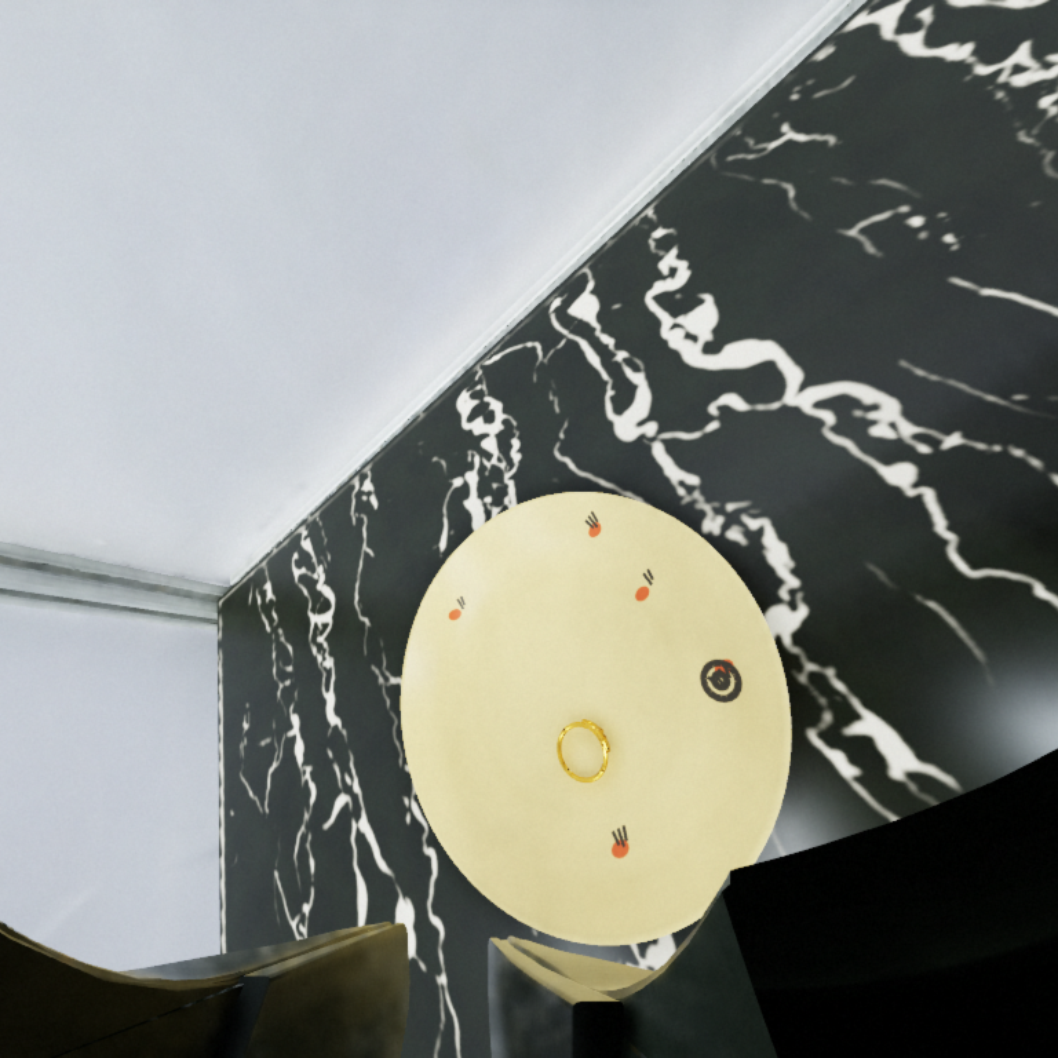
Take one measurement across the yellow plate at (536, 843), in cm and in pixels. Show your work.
Physical span ~ 14.6 cm
Opposite edges: (451, 859), (736, 574)
Span in pixels = sqrt((736 - 451)**2 + (859 - 574)**2) = 403 px
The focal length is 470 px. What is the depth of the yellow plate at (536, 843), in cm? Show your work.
Depth = focal length * physical span / span in pixels = 470 * 14.6 / 403 = 17.0 cm
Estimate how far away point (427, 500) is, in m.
0.269
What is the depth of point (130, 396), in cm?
26.6
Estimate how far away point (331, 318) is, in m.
0.268
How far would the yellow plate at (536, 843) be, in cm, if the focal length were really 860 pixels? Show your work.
Depth = focal length * physical span / span in pixels = 860 * 14.6 / 403 = 31.2 cm
